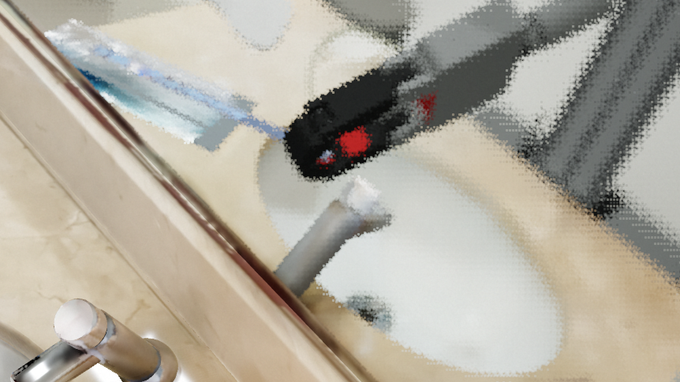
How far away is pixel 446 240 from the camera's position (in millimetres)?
618

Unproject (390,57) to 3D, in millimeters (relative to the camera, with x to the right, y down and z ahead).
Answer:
(33, -86, 601)

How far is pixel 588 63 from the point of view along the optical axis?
0.506m

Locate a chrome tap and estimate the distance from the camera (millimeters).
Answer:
(133, 353), 738 millimeters

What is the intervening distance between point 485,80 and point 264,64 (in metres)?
0.197

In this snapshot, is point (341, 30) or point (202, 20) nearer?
point (341, 30)

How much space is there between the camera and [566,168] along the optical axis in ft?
1.761

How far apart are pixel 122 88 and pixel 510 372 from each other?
0.433 m

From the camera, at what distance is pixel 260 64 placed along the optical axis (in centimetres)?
69.2

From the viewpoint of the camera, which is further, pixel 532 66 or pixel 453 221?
pixel 453 221

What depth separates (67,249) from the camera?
34.49 inches

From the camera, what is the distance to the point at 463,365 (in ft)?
2.107

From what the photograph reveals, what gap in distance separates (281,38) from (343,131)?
83 mm

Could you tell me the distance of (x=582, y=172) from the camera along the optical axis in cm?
53.0

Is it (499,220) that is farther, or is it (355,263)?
(355,263)

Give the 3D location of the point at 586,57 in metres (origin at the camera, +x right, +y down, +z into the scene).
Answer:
(0.131, -0.071, 0.506)

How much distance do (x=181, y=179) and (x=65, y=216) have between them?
164 millimetres

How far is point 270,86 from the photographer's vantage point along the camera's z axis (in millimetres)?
691
